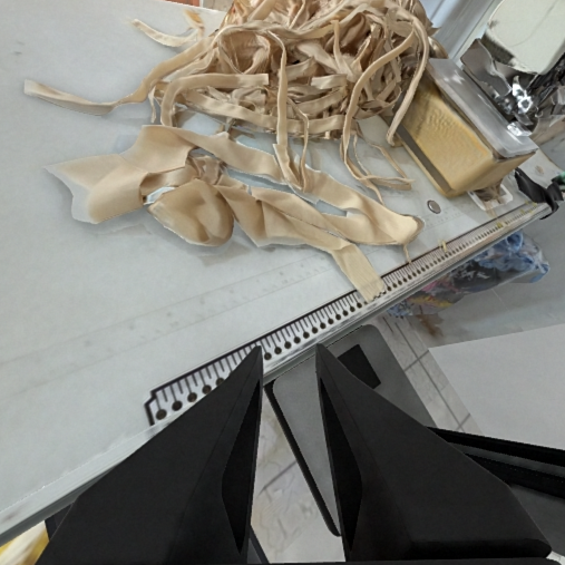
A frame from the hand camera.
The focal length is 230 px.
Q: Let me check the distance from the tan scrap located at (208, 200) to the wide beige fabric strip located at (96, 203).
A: ~8.0 centimeters
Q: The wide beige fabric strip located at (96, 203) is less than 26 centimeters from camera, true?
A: yep
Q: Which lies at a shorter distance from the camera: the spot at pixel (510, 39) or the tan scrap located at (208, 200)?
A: the tan scrap located at (208, 200)
